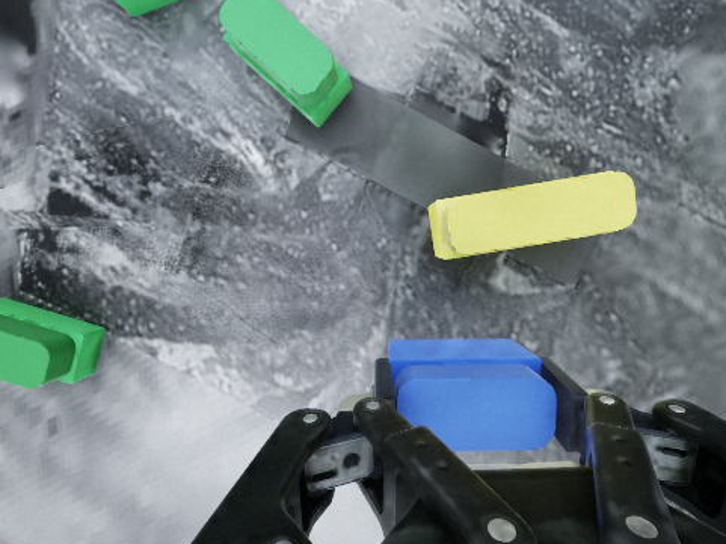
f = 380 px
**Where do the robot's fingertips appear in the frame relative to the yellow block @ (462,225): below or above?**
below

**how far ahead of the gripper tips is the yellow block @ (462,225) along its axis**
around 25 mm

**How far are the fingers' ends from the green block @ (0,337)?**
around 239 mm

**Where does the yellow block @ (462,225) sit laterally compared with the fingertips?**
right: 5 mm

